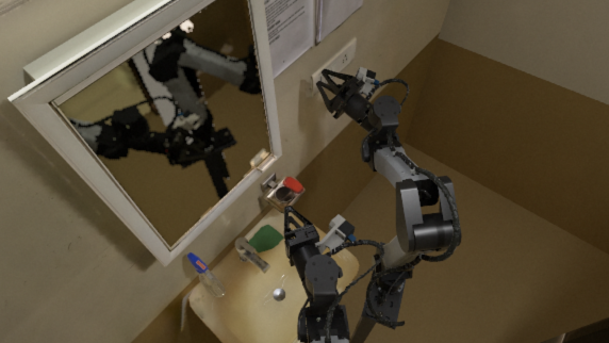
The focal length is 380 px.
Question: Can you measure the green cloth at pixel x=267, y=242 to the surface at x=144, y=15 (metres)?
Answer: 0.98 metres.

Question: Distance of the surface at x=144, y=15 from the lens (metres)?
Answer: 0.45 metres.

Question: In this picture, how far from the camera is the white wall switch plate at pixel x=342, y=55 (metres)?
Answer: 1.15 metres.

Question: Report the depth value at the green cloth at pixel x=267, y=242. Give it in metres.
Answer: 1.32 metres.

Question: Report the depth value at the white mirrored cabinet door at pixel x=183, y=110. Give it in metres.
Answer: 0.59 metres.

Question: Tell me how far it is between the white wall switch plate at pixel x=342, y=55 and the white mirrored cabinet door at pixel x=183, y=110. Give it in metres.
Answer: 0.69 metres.

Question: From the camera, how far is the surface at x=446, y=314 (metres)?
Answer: 1.97 metres.

